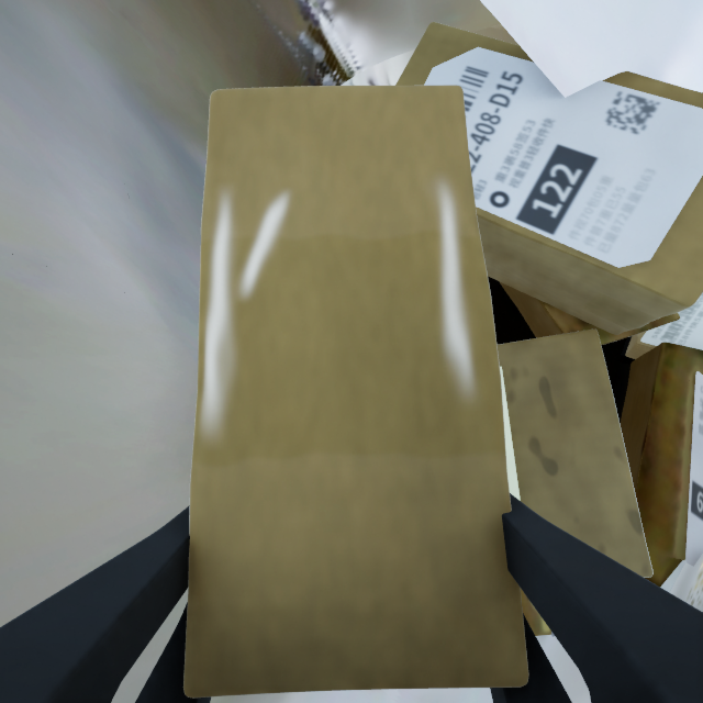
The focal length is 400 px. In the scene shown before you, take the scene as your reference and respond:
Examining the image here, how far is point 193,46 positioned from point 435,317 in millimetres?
248

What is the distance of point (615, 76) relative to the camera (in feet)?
0.554

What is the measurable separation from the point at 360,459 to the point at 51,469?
87mm

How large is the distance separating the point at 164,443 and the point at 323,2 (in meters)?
0.260

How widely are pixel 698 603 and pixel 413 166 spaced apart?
0.269 metres

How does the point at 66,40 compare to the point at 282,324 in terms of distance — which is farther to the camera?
the point at 66,40

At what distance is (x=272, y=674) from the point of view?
0.231ft

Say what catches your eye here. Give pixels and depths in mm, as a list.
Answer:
- brown parcel (286, 590): 73 mm

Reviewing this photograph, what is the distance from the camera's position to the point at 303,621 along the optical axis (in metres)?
0.072

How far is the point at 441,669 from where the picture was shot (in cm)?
7.2

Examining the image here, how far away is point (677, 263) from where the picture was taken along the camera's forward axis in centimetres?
15.7

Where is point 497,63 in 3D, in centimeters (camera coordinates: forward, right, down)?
(18.7, 6.7, -13.3)

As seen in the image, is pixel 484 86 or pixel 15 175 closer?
pixel 15 175

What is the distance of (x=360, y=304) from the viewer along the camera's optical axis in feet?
0.279

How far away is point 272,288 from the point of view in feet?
0.279

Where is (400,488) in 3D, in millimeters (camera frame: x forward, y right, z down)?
(78, 9, 26)

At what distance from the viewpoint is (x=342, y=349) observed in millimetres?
83

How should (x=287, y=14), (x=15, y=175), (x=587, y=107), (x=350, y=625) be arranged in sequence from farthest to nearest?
(x=287, y=14) > (x=587, y=107) > (x=15, y=175) > (x=350, y=625)
